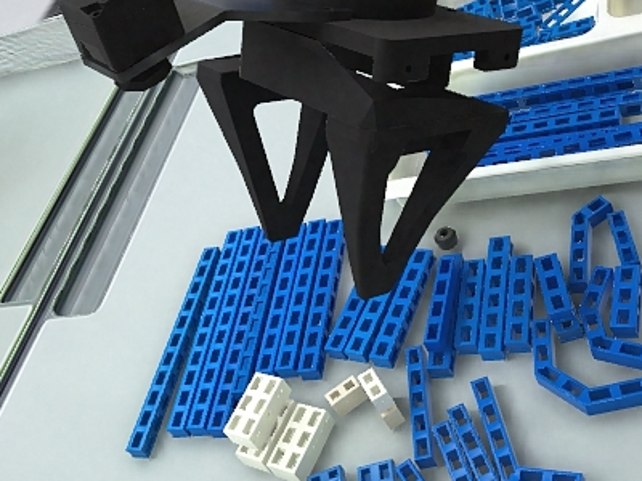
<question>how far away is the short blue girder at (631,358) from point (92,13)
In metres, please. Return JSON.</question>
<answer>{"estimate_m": 0.242}</answer>
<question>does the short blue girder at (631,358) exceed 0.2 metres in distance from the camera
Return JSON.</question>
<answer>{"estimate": true}</answer>
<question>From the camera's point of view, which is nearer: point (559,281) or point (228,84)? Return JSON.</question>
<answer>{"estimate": "point (228,84)"}</answer>
